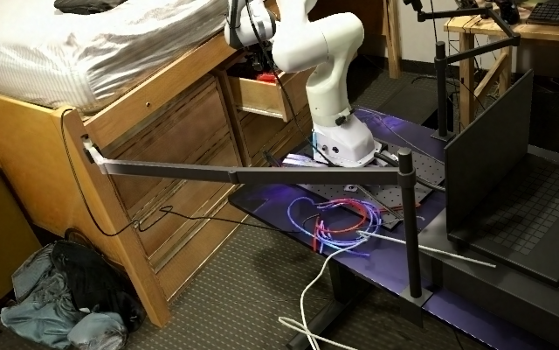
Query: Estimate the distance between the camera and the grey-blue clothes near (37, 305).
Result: 2.46 metres
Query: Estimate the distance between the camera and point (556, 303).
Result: 1.12 metres
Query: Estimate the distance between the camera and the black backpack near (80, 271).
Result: 2.33 metres
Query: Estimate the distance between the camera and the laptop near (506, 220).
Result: 1.29 metres
